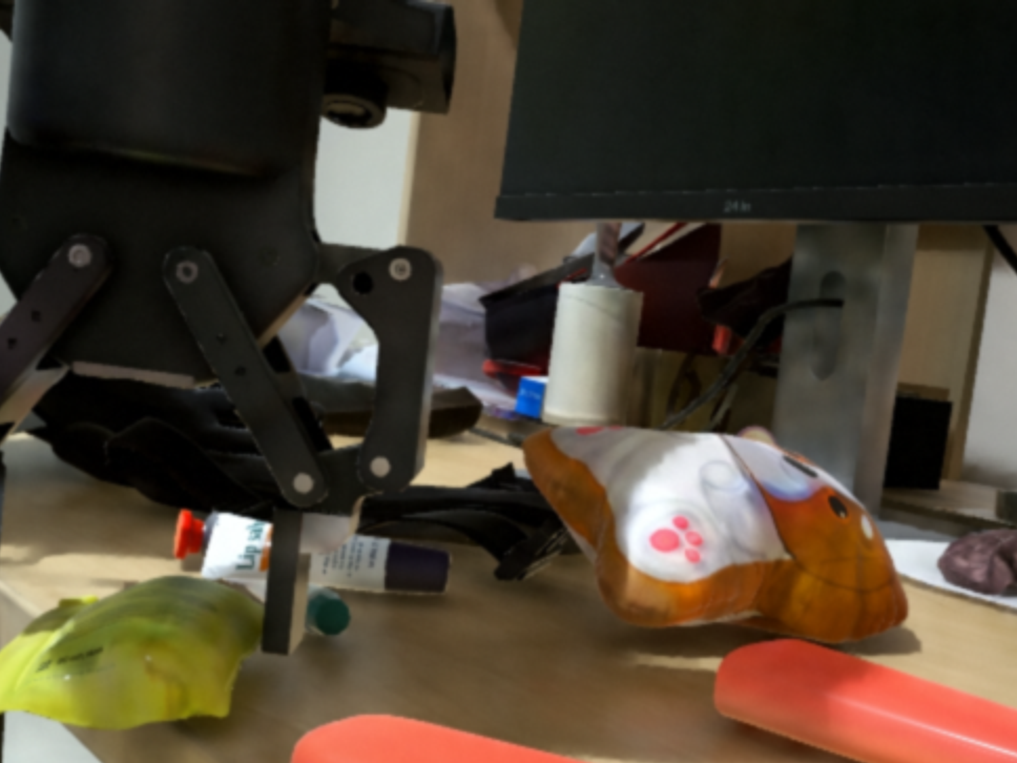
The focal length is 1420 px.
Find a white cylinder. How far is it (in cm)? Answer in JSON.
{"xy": [610, 310], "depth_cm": 110.0}
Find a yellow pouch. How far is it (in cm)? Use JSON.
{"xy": [204, 640], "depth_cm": 33.1}
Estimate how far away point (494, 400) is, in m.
1.223
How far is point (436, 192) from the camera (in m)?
1.361
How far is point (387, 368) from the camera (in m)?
0.340
